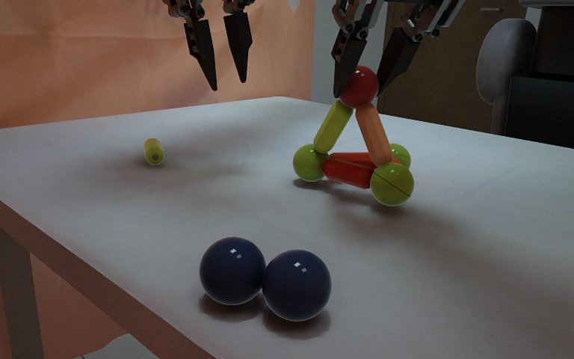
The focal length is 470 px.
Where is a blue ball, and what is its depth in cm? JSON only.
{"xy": [231, 269], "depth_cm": 22.6}
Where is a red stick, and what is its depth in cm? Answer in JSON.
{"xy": [362, 180], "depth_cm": 38.5}
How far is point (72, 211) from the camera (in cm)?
34.9
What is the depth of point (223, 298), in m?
0.230
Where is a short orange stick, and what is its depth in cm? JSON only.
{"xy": [374, 133], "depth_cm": 37.1}
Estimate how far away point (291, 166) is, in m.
0.484
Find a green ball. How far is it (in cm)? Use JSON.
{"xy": [386, 191], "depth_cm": 36.2}
